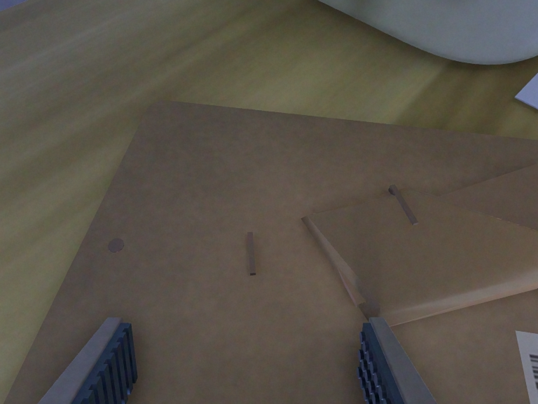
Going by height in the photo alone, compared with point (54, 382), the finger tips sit higher.
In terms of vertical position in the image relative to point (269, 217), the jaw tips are further down.
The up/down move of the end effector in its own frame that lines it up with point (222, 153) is 5 centimeters up.
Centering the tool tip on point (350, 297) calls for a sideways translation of 3 centimeters to the right.
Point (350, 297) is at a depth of 13 centimeters.
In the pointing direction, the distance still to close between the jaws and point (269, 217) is 4 centimeters.
